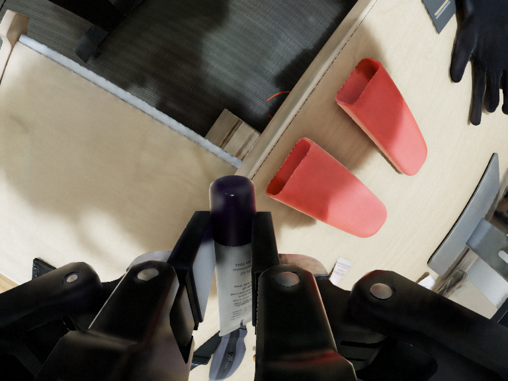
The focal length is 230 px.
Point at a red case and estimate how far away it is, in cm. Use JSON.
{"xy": [316, 177], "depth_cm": 13.9}
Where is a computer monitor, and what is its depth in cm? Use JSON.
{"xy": [483, 198], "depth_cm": 28.1}
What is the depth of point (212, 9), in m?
0.655
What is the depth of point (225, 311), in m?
0.094
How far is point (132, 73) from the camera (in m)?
0.688
